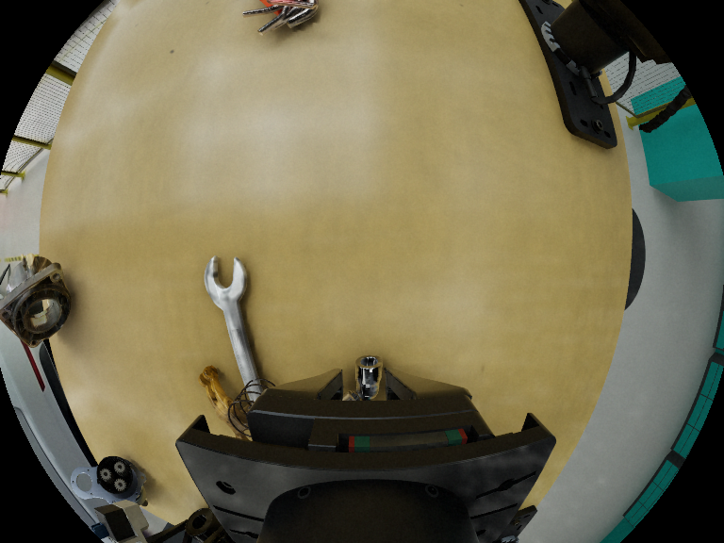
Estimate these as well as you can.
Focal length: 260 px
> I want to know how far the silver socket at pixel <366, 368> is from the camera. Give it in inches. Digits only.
5.6
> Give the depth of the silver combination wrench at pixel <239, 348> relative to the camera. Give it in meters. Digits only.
0.147
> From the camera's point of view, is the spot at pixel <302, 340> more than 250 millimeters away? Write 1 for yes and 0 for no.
0
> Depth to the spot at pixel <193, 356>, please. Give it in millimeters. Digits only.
156
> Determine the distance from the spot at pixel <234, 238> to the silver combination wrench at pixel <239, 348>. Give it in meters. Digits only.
0.070
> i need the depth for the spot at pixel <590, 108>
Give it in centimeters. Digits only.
12.8
